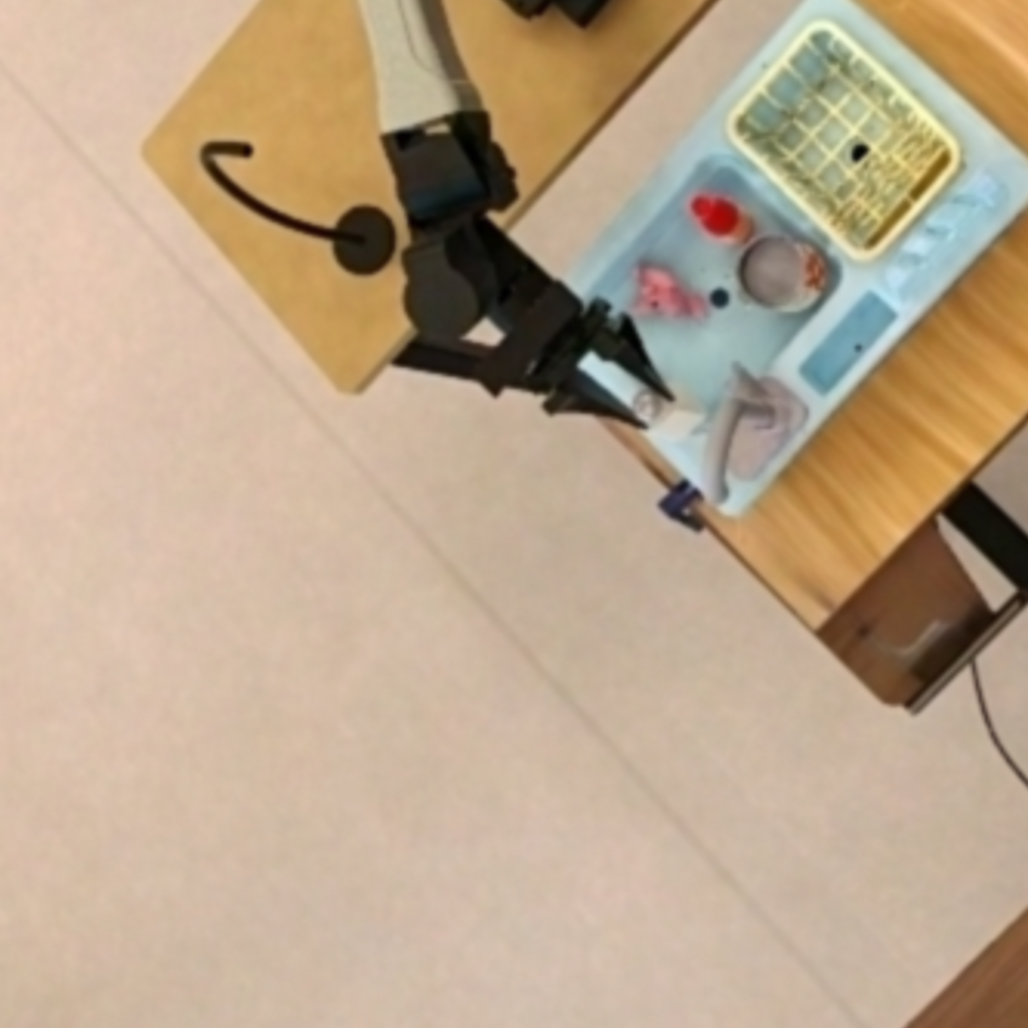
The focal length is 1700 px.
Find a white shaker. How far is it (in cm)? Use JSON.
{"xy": [659, 412], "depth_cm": 134.1}
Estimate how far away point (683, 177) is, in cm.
150.7
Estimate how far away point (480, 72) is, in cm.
170.1
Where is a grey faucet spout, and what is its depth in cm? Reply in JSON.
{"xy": [723, 424], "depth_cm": 132.3}
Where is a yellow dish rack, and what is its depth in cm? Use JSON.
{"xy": [902, 220], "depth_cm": 142.9}
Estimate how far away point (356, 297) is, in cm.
174.6
